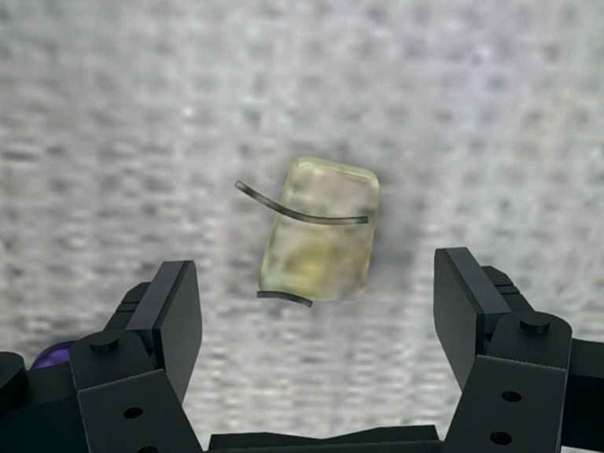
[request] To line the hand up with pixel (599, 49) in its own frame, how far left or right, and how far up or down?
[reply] right: 6.6 centimetres / up: 5.5 centimetres
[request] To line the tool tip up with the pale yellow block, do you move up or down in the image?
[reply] up
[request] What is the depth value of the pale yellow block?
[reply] 15.8 centimetres
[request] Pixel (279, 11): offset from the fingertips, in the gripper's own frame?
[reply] left: 0.8 centimetres / up: 6.4 centimetres / forward: 1.1 centimetres
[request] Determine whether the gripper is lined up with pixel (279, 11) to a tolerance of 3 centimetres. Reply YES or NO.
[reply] NO
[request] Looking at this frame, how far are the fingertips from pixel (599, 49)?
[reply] 8.8 centimetres
